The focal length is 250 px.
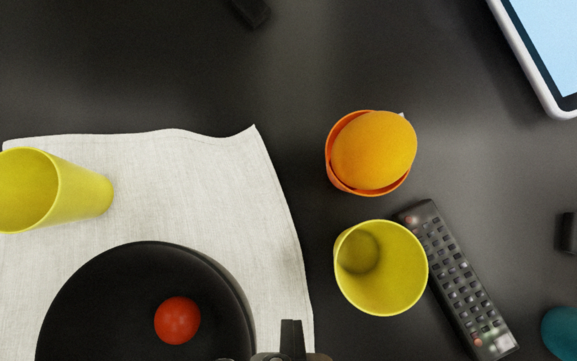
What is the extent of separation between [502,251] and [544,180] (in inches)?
4.02

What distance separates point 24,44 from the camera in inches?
13.18

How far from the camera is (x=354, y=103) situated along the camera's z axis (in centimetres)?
31.7

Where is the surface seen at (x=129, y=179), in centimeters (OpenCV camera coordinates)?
(-19.2, -0.1, 30.5)

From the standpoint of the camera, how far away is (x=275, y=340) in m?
0.276

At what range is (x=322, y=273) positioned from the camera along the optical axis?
0.289 metres

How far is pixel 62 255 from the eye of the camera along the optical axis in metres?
0.294

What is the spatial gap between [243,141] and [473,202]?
28.1 cm

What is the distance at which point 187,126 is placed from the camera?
0.316 m

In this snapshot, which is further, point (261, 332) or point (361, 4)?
point (361, 4)

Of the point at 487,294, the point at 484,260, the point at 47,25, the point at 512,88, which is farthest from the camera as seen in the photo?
the point at 47,25

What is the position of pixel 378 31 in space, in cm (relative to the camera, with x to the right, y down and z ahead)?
(11.8, -19.4, 33.0)

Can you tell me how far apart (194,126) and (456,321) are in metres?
0.366

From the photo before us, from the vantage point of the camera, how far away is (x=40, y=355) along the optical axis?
0.197 metres

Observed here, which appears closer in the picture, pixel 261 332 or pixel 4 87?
pixel 261 332

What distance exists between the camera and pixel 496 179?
301mm

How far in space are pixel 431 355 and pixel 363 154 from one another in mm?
249
